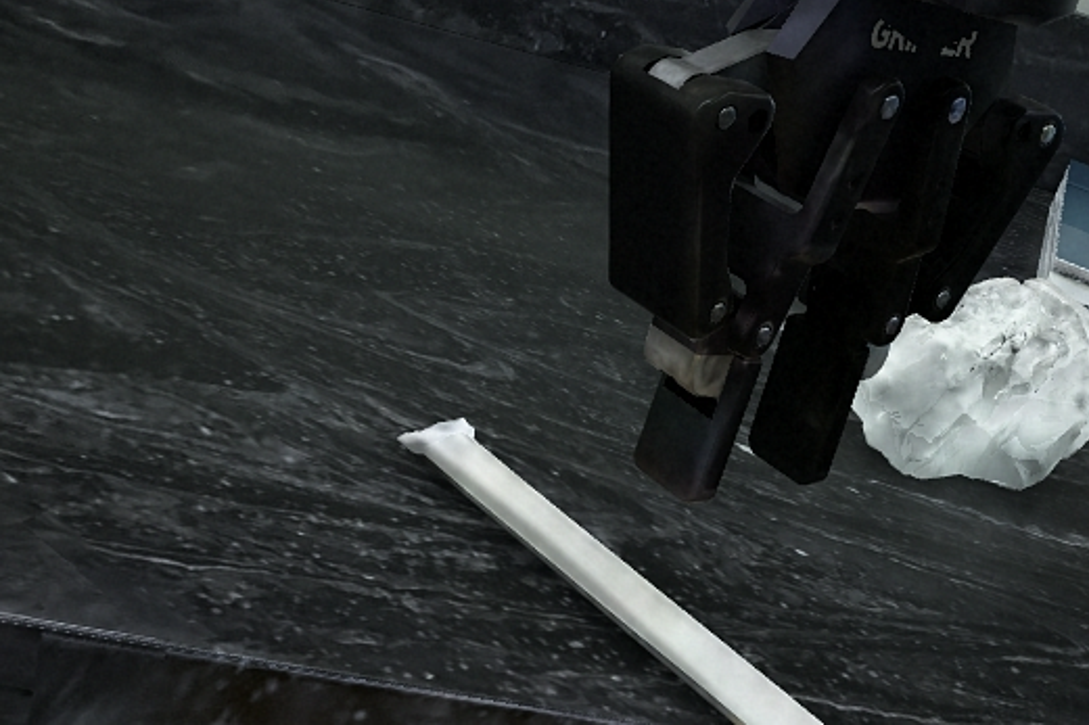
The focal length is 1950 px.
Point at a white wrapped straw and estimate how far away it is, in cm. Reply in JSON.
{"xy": [529, 521], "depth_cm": 50.6}
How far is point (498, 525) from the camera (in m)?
0.518
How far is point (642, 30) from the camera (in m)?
1.022
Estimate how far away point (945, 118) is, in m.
0.435
